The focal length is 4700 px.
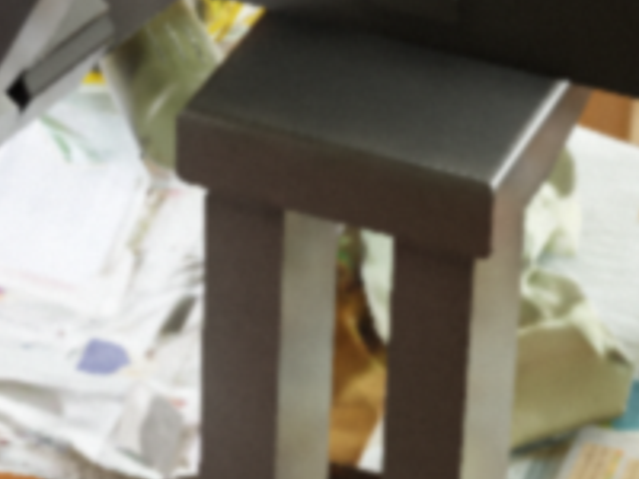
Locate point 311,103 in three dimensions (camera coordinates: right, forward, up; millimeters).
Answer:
(-4, 2160, 62)

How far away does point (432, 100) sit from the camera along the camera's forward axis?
7.105ft

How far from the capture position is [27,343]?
2.798 meters

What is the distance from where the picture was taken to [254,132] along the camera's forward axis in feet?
7.033

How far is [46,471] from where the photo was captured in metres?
2.779

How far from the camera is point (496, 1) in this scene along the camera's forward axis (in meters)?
2.174

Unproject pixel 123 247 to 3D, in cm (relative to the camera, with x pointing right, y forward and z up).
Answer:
(-11.9, 283.5, -0.5)

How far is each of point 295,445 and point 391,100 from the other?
0.204m

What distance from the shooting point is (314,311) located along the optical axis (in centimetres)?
225.4

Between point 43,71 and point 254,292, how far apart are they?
1.429 ft

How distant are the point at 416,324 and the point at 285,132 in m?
0.113

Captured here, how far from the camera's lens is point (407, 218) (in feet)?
7.002

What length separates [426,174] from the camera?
83.41 inches

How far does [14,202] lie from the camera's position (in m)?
2.855

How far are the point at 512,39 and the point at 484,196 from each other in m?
0.103

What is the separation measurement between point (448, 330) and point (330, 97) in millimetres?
121

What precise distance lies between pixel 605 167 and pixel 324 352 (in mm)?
819

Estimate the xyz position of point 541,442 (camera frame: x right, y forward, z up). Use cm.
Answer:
(13.4, 283.3, -12.2)
